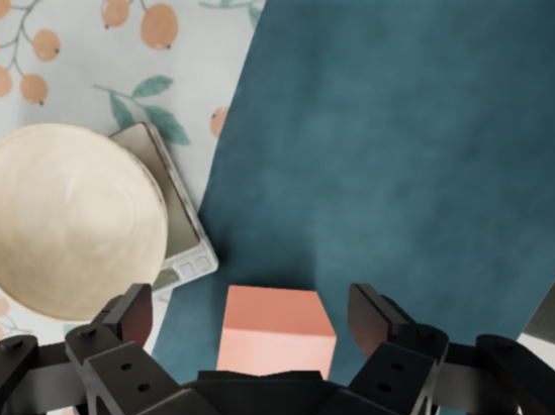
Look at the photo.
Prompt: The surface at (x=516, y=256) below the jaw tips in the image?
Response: no

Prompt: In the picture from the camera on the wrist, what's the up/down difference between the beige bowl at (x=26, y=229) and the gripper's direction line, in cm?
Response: 1.3 up

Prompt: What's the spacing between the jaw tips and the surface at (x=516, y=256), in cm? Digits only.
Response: 23.9

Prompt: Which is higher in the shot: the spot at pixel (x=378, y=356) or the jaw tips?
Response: the jaw tips

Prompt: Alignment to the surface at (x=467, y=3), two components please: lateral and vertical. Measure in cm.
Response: 15.0 to the right, then 16.3 up

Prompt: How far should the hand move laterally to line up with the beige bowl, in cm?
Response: 14.8 to the left

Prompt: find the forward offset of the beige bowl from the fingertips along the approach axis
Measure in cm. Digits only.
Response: 8.0

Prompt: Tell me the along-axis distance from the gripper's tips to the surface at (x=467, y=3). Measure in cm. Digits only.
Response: 11.0

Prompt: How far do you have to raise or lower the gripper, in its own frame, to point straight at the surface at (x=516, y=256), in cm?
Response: 1.6 down

